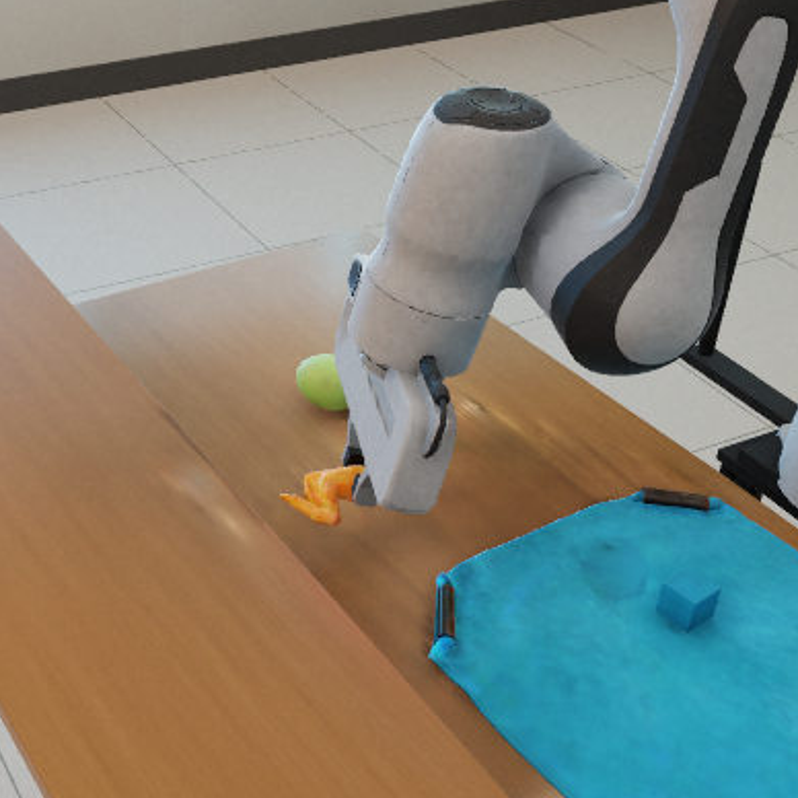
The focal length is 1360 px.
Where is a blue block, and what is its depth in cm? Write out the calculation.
Pixel: (683, 597)
Opposite edges: (672, 622), (703, 576)
Span in the image = sqrt((703 - 672)^2 + (622 - 576)^2) = 55 px
True span: about 3.9 cm
Depth = focal length * true span / span in the image = 1360 * 3.9 / 55 = 96.4 cm
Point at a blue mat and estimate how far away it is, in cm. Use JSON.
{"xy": [749, 739], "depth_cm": 86.5}
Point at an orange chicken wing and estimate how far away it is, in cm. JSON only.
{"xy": [321, 486], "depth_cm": 99.0}
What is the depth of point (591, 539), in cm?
102.6
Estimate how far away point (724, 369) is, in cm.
131.3
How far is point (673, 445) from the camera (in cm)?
113.0
